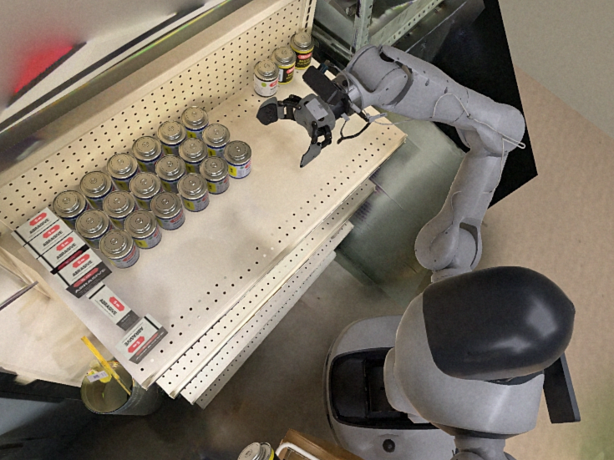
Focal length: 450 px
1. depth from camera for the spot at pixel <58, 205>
I'd estimate 975mm.
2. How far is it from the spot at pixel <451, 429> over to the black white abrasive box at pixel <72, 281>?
Roughly 813mm.
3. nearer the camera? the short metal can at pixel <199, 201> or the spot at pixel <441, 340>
That's the spot at pixel <441, 340>.
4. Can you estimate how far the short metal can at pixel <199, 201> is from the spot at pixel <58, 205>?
Estimated: 295mm.
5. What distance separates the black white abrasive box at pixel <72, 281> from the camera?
About 927mm from the camera.
